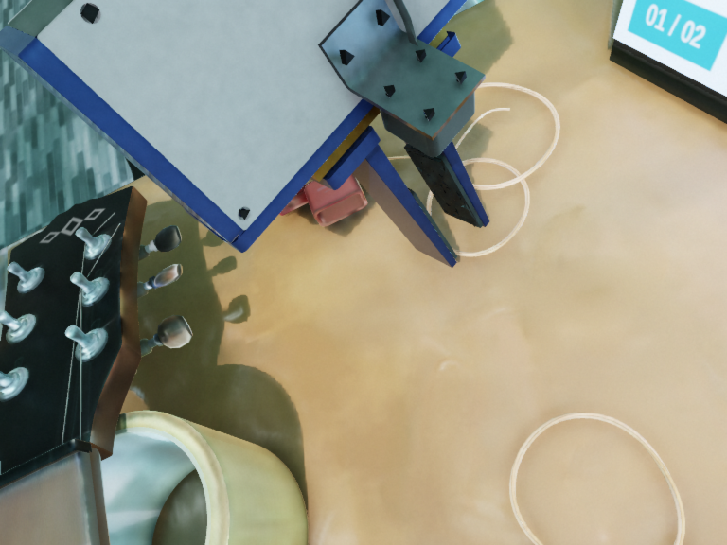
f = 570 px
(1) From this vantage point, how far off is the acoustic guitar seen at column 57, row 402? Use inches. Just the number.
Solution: 9.0
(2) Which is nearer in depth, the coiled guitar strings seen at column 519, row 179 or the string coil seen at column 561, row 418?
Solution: string coil
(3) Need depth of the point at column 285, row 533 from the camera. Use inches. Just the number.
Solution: 9.5
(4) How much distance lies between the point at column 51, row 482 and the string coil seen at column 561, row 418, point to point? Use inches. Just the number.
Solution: 8.0
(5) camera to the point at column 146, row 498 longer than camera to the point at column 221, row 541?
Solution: yes
